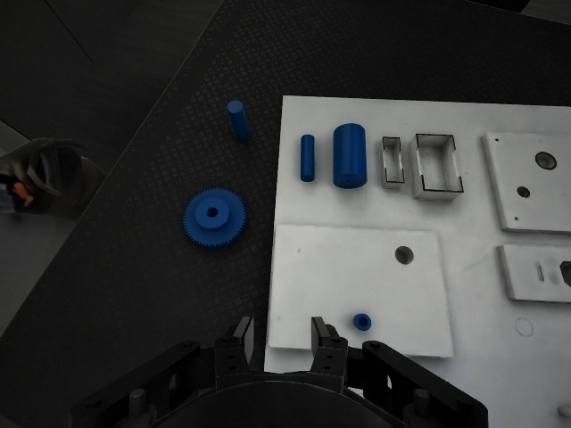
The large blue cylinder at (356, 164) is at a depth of 10.3 inches.
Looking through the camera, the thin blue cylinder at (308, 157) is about 11.2 inches away.
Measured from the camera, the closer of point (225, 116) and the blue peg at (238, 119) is the blue peg at (238, 119).
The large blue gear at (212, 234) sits 10.5 inches from the camera.
